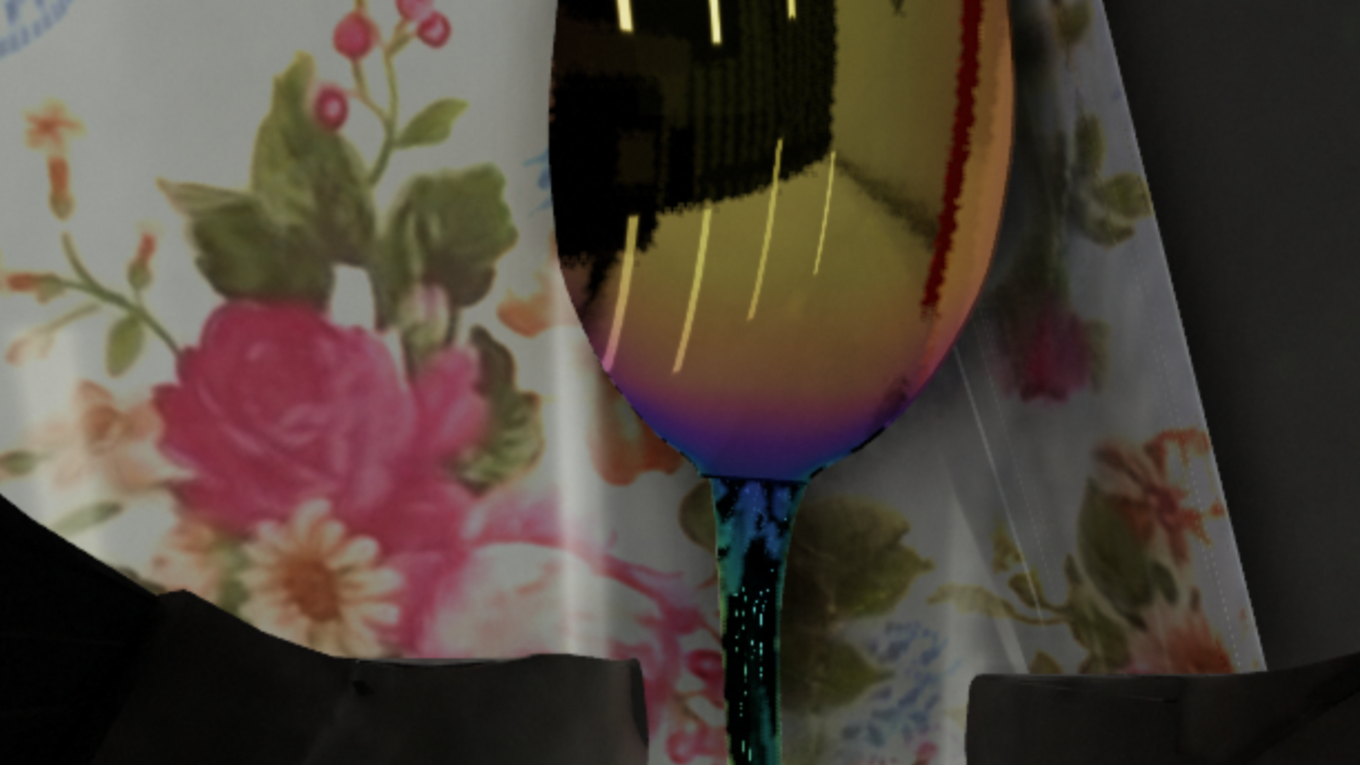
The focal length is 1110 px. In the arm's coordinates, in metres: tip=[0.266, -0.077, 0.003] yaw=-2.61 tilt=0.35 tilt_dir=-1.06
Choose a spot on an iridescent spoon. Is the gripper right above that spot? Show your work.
Iridescent spoon: at (801, 136)
Where the gripper would land: (808, 620)
Offset right in the picture ≈ 0.000 m
Offset up in the picture ≈ 0.049 m
Picture right, in the arm's axes = (cos(yaw), sin(yaw)) = (cos(-2.61), sin(-2.61)) = (-0.862, -0.507)
Picture up, in the arm's axes = (-sin(yaw), cos(yaw)) = (0.507, -0.862)
Move = offset right × picture right + offset up × picture up = 0.000 × (-0.862, -0.507) + 0.049 × (0.507, -0.862) = (0.025, -0.042) m
Goal = tip + move = (0.266, -0.077) + (0.025, -0.042) = (0.291, -0.119) m
Length of the move = √(0.025² + (-0.042)²) = 0.049 m
Lined up (within 0.02 m)? 0.049 ≥ 0.02, so no
